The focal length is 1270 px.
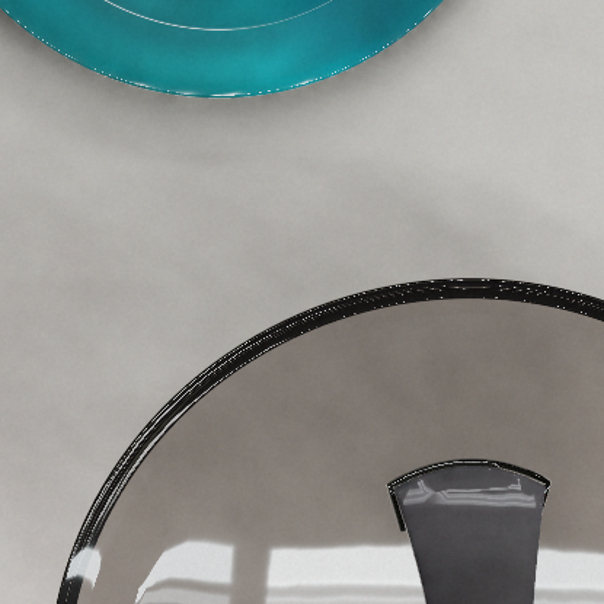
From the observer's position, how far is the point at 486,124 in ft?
0.718

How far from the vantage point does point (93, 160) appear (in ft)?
0.707

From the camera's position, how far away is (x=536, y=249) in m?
0.222

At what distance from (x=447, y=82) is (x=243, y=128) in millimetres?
36

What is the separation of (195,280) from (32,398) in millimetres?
35

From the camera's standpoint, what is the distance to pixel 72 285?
0.714 feet

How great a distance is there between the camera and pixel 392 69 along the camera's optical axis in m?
0.217

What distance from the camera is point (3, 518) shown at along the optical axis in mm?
222

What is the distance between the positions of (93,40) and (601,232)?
9.3 centimetres

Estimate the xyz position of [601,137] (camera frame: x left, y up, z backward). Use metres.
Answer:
(-0.052, 0.028, -0.220)

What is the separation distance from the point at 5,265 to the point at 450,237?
77 millimetres

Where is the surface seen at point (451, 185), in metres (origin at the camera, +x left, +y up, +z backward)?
(-0.026, 0.020, -0.220)

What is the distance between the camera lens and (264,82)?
0.674 feet

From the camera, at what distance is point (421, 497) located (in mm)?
164

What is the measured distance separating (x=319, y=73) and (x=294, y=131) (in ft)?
0.047

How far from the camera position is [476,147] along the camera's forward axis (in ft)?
0.719

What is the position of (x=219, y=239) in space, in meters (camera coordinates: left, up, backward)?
(0.014, 0.011, -0.218)

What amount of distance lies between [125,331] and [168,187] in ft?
0.086
